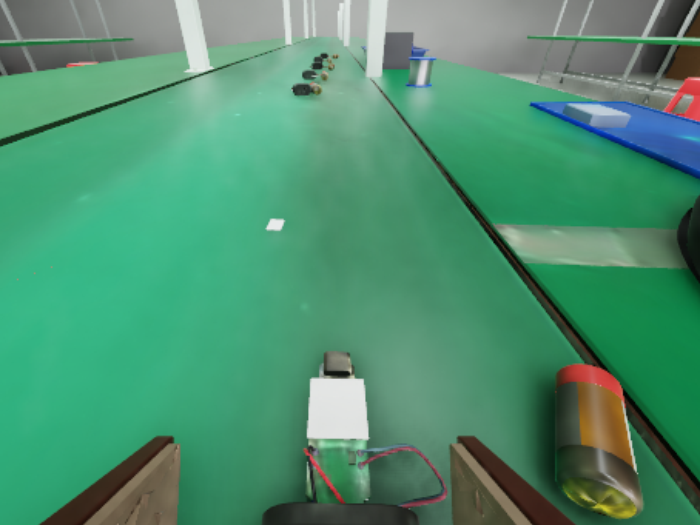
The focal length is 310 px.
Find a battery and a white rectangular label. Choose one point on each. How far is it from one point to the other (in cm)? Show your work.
Battery: at (599, 427), depth ≈ 7.9 cm
White rectangular label: at (333, 417), depth ≈ 8.9 cm
Offset in the image plane ≈ 6.7 cm
Depth offset = 8.9 − 7.9 = 1.0 cm
Straight-line distance = √(offset in the image plane² + depth offset²) = √(6.7² + 1.0²) = 6.8 cm
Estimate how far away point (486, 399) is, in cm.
10.1
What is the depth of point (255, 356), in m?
0.11
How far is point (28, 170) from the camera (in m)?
0.25
